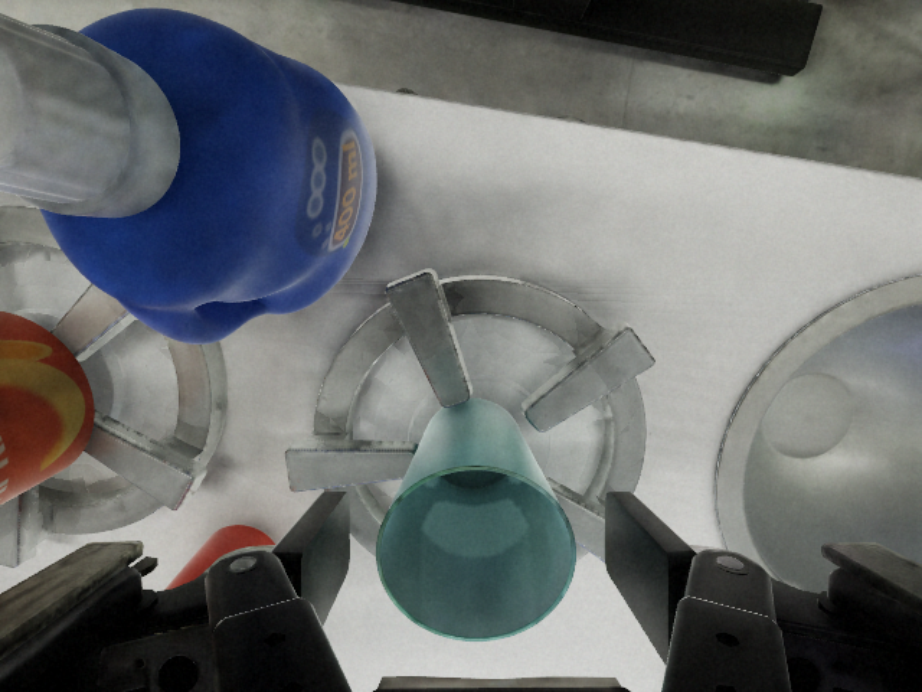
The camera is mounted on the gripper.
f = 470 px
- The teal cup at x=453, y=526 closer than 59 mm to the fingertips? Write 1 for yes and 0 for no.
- 1
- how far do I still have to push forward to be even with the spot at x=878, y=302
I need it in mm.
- Approx. 47 mm
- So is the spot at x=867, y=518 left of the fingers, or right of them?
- Right
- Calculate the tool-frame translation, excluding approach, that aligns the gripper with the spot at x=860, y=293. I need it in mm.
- Right: 149 mm, up: 67 mm
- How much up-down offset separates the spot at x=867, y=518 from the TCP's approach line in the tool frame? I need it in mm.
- Down: 47 mm
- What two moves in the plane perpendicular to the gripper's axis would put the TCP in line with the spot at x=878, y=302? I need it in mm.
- Right: 155 mm, up: 63 mm
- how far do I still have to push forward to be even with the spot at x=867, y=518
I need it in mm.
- Approx. 110 mm
